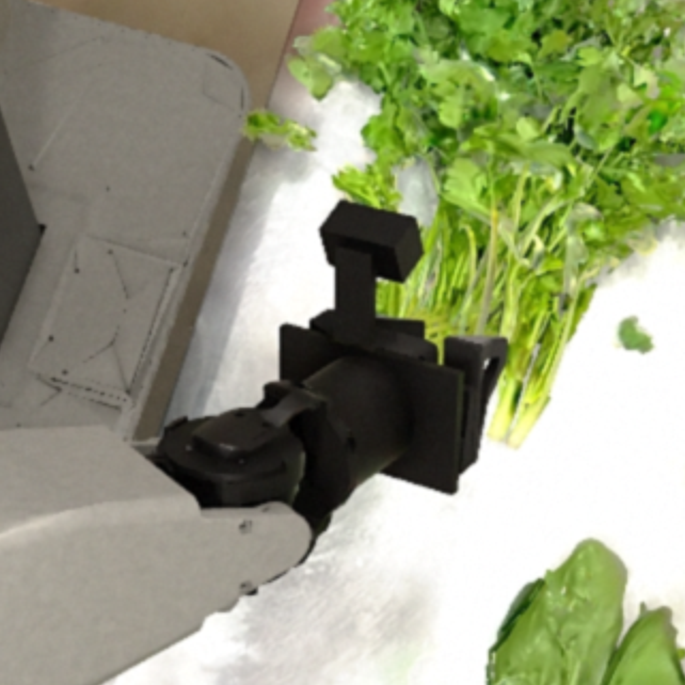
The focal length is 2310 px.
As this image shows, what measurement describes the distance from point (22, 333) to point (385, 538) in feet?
1.885

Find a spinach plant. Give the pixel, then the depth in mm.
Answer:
[560, 602], 1279 mm

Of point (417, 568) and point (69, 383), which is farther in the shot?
point (69, 383)

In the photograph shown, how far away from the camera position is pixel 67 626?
96.4 cm

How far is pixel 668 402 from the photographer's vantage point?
4.460 feet

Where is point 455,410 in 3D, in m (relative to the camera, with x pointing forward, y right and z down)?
(1.116, 0.054, 0.033)

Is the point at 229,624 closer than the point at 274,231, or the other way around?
the point at 229,624

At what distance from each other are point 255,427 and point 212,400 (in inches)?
12.89

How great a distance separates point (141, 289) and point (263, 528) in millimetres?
844

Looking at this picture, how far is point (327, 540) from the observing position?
52.42 inches

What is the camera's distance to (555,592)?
4.207ft

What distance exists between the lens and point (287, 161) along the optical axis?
1417 mm

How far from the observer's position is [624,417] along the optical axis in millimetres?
1356

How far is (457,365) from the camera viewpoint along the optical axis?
3.745ft

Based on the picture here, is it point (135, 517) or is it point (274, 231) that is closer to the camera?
point (135, 517)

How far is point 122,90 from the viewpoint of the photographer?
1.892 m

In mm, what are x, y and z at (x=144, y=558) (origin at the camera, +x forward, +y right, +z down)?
(974, -84, 91)

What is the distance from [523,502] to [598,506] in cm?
4.3
